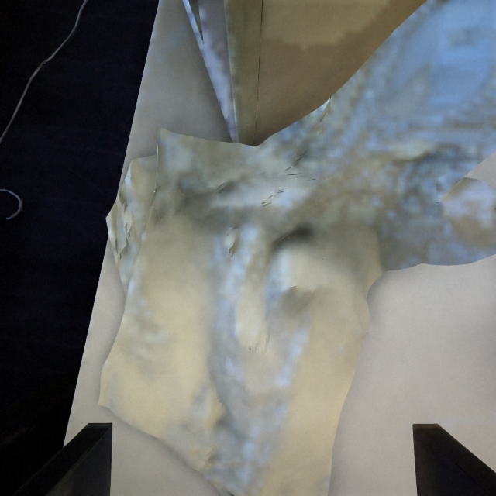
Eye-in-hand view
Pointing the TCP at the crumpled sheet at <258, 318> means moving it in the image up.
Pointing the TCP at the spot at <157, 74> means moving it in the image up.
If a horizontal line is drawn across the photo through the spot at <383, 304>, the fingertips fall below it.
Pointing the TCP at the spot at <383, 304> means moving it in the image up.
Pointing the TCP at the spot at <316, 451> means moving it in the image down.
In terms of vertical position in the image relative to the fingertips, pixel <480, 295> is further up.
